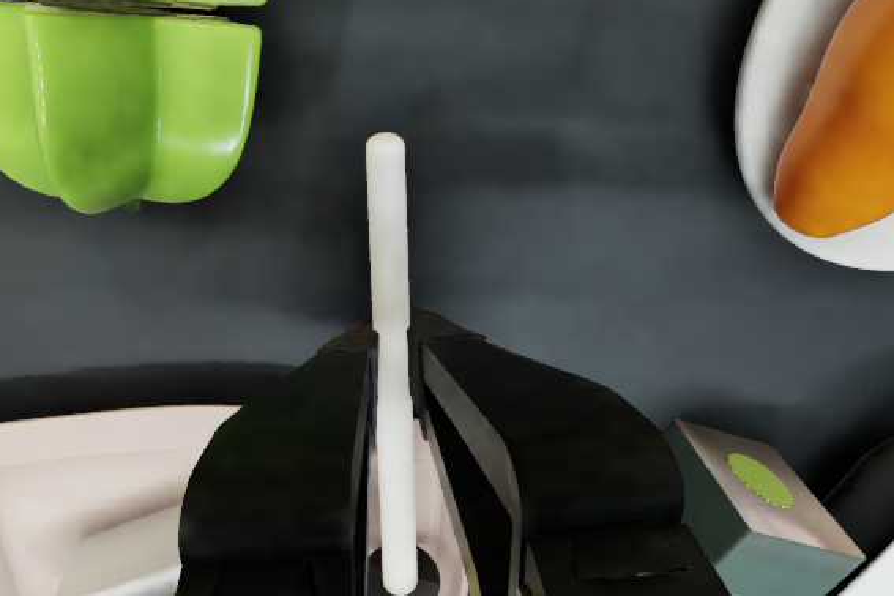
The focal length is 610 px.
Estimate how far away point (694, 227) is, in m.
0.145
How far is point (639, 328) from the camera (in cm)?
15.9
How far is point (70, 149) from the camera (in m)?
0.082
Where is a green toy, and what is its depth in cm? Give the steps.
Location: (90, 68)
Edge pixels: (78, 210), (93, 4)
Apparent span = sqrt((93 - 78)^2 + (210 - 4)^2) = 207 px
Real span: about 2.9 cm
Depth = focal length * real span / apparent span = 610 * 2.9 / 207 = 8.5 cm
